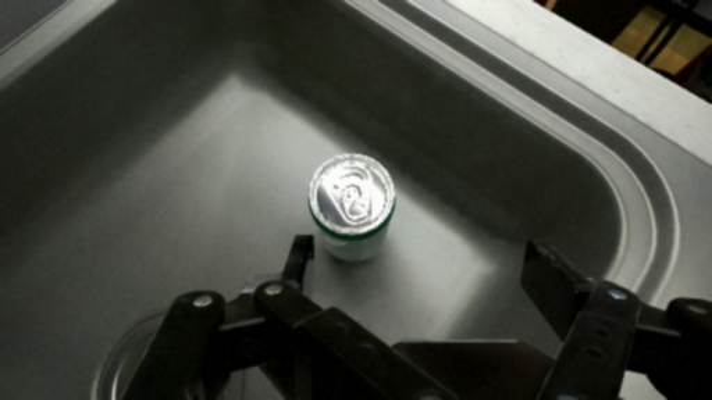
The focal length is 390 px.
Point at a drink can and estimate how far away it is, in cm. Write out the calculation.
Position in the image: (345, 196)
Edge pixels: (308, 207), (394, 207)
Size in the image = 394 - 308 = 86 px
Real size: about 5.3 cm
Distance from the camera = focal length * real size / size in the image = 390 * 5.3 / 86 = 24.0 cm
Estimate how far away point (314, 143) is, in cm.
37.1
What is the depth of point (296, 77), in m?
0.376
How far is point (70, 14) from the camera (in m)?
0.265
